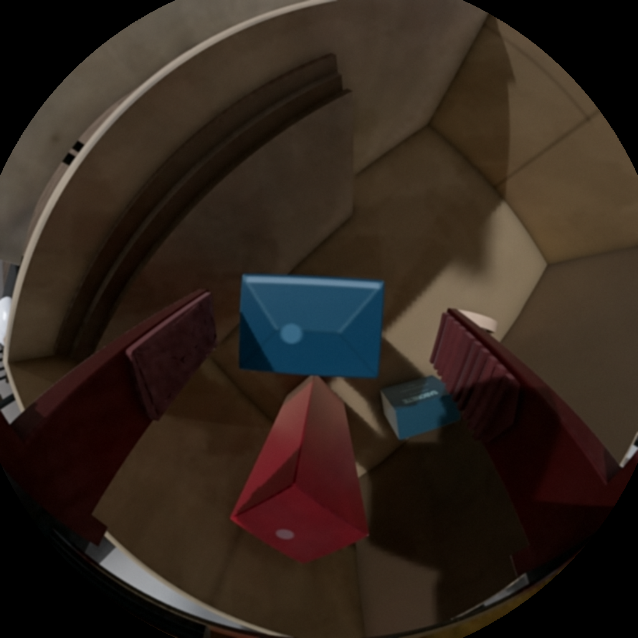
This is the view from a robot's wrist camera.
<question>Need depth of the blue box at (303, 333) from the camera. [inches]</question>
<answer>3.6 in</answer>
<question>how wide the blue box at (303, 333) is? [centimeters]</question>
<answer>3.8 cm</answer>
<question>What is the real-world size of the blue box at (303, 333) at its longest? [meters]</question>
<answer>0.055 m</answer>
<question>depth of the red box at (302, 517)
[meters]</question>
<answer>0.082 m</answer>
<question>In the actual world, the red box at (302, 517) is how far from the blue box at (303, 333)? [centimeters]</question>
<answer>8.4 cm</answer>
